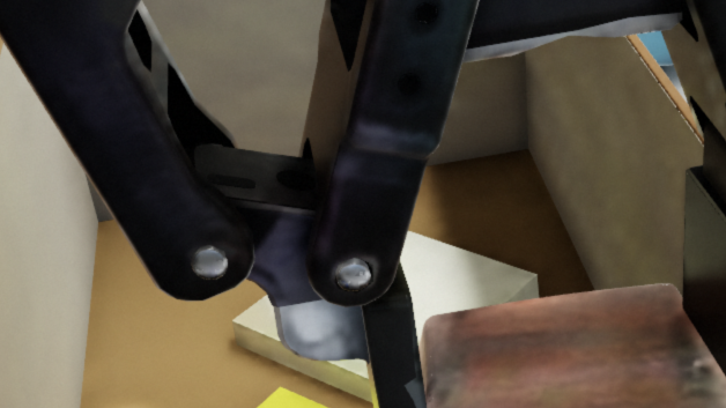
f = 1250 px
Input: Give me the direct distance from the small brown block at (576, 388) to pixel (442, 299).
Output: 25.5 cm
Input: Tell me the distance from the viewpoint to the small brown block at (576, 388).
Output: 19.4 cm
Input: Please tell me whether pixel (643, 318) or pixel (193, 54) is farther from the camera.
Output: pixel (193, 54)
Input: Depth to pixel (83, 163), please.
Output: 15.3 cm
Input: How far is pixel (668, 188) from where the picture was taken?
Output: 34.4 cm
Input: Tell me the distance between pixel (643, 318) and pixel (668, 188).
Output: 14.5 cm
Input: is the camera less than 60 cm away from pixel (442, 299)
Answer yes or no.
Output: yes
